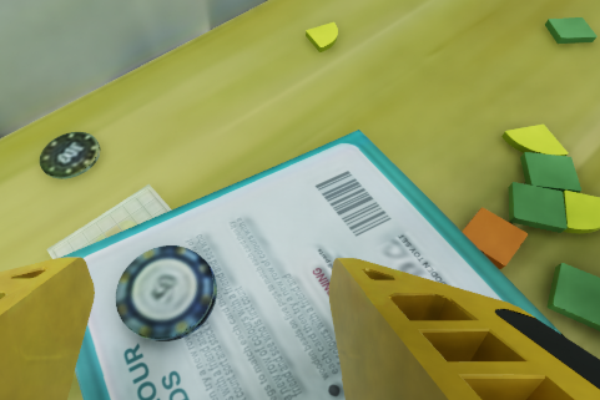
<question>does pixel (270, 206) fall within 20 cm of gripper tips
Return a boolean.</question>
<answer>True</answer>
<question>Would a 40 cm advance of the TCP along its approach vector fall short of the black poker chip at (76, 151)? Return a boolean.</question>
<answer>False</answer>
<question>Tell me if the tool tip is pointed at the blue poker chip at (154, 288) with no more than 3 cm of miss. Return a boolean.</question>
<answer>False</answer>
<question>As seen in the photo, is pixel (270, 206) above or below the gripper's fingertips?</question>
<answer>Above</answer>
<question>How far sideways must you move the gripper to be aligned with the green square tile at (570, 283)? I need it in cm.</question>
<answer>16.7 to the right</answer>
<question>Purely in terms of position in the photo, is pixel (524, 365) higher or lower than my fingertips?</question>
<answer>Lower</answer>
